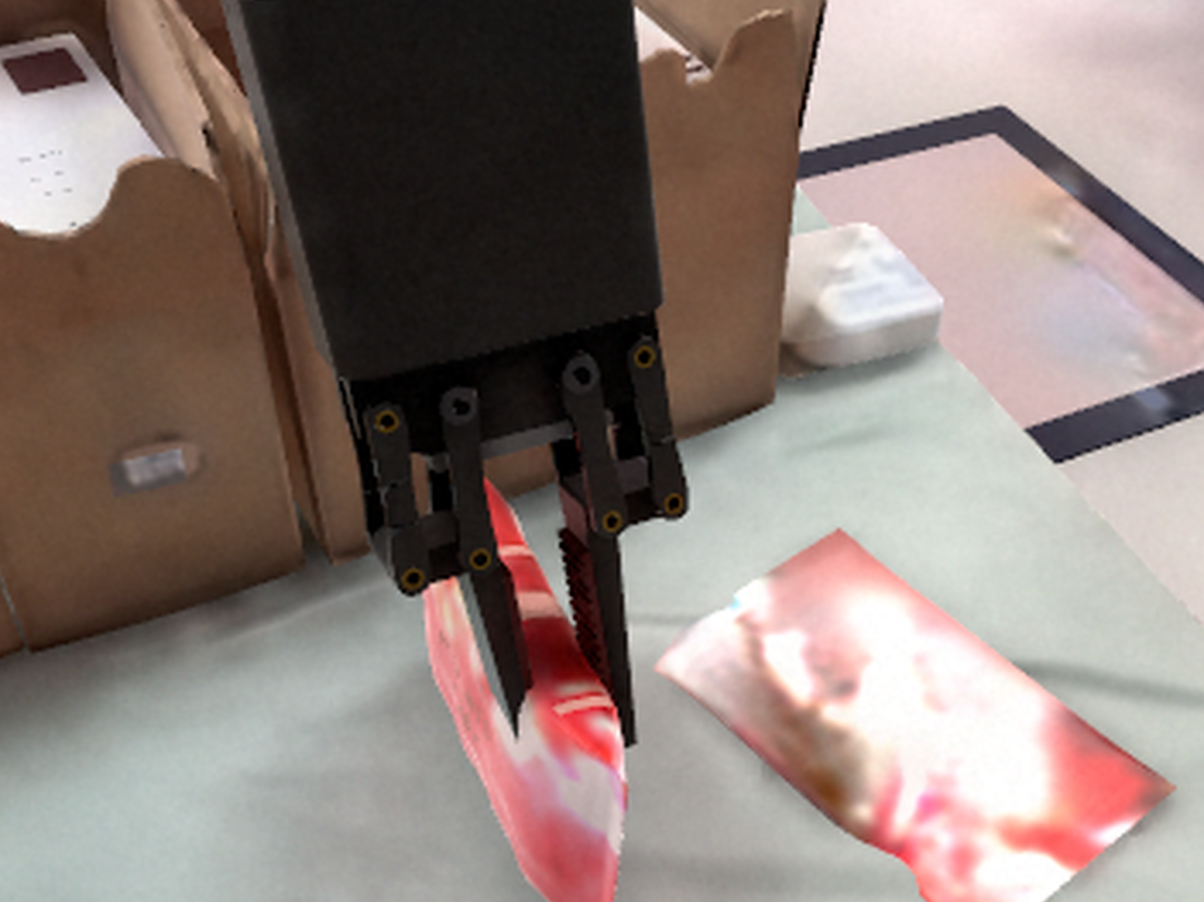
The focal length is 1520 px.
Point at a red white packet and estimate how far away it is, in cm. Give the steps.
Location: (831, 646)
Endpoints: (735, 593), (1080, 869)
Apparent span = √((1080 - 735)² + (869 - 593)²) = 442 px
Actual span ≈ 18.1 cm
Distance = focal length × actual span / apparent span = 1520 × 18.1 / 442 = 62.2 cm
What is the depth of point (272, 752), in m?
0.566
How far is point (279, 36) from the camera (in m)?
0.348
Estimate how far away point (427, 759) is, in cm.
56.7
